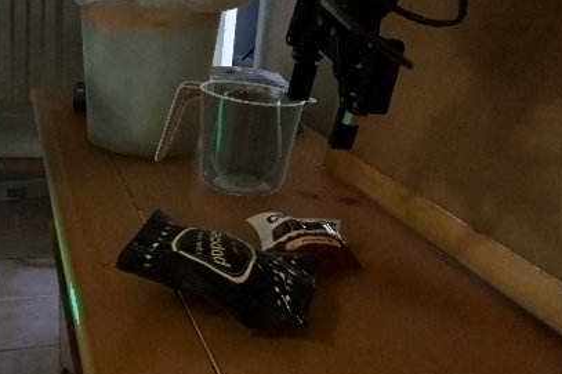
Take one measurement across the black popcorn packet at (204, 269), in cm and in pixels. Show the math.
Physical span ≈ 15.5 cm
Edges: (125, 246), (311, 300)
Span in pixels = √((311 − 125)² + (300 − 246)²) = 194 px
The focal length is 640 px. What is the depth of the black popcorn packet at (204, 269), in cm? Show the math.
Depth = focal length × physical span ÷ span in pixels = 640 × 15.5 ÷ 194 = 51.1 cm
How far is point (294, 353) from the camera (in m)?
0.477
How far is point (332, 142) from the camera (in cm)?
54.1
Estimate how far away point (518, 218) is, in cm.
60.5
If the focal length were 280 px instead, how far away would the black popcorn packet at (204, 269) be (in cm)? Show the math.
Depth = focal length × physical span ÷ span in pixels = 280 × 15.5 ÷ 194 = 22.4 cm
